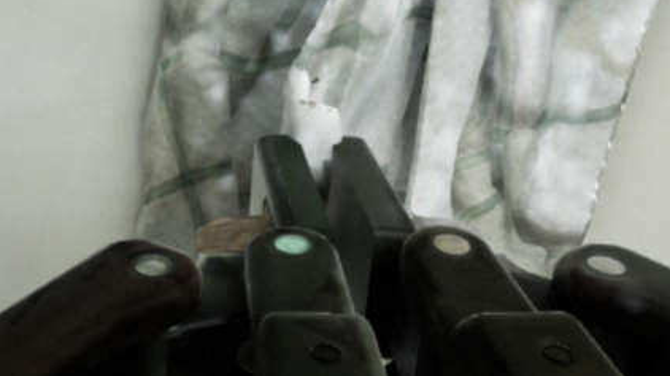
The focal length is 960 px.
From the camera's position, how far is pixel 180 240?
0.227 meters

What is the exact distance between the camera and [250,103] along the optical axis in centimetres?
21.2

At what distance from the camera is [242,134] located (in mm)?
216

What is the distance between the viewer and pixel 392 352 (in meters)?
0.144

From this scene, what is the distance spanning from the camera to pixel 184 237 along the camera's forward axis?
226 millimetres

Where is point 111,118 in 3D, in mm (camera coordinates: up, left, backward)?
(16, 50, -210)

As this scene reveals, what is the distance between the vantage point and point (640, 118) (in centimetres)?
25.2

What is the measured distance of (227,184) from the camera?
22.0 centimetres

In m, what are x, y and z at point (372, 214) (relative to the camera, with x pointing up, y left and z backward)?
(-0.004, -0.005, -0.141)

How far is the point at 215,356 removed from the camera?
0.120 meters

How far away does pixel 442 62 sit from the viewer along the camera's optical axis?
0.214m
